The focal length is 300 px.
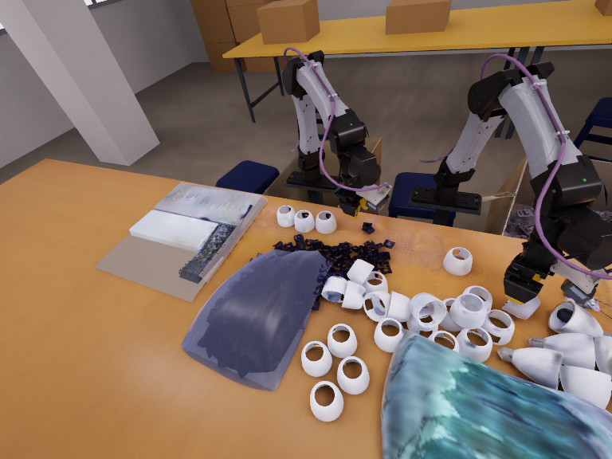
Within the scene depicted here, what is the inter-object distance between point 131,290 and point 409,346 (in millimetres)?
787

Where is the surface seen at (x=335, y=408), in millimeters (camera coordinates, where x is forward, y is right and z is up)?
(566, 55, -336)

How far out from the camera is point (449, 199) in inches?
36.54

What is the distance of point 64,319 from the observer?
2.816ft

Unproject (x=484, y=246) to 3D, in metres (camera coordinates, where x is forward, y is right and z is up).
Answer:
(0.823, 0.489, -0.047)

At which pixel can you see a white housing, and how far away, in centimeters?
[463,339], 61.8 centimeters

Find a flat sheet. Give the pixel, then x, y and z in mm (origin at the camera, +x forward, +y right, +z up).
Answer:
(161, 275), at (917, -440, -140)

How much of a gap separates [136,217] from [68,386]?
61.3 centimetres

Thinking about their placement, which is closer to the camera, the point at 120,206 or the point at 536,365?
the point at 536,365

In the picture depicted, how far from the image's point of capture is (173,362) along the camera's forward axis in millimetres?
717

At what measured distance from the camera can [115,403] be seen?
669 mm

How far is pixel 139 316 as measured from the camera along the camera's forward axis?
826mm

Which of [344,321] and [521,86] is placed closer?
[521,86]

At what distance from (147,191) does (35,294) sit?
1.717ft

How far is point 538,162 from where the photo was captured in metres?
0.530

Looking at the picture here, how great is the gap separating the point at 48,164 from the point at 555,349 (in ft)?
7.254

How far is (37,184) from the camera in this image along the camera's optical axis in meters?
1.471

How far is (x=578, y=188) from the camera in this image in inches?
19.40

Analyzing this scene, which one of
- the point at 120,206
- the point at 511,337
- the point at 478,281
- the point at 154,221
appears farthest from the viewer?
the point at 120,206

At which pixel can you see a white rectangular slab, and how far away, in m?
[160, 233], 1.023 m
